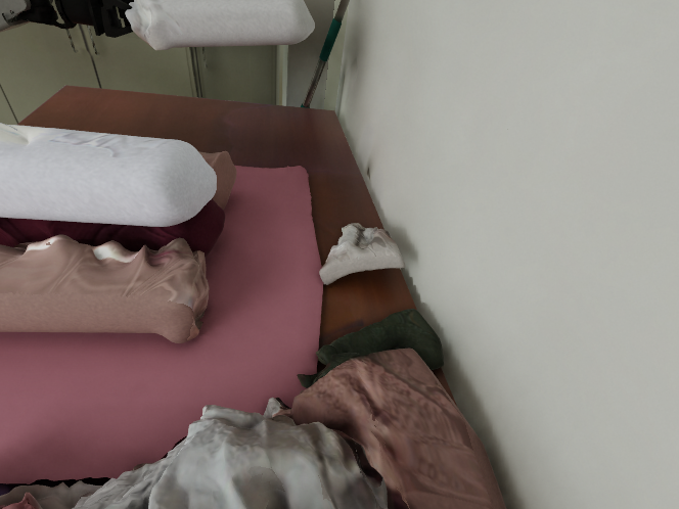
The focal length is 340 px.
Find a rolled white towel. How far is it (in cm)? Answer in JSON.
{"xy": [170, 21], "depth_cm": 65.8}
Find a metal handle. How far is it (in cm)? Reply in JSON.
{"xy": [330, 44], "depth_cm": 97.9}
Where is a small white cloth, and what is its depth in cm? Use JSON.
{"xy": [370, 248], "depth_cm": 54.5}
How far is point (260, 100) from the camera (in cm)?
184.3
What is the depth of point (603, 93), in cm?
25.7
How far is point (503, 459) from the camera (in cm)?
37.1
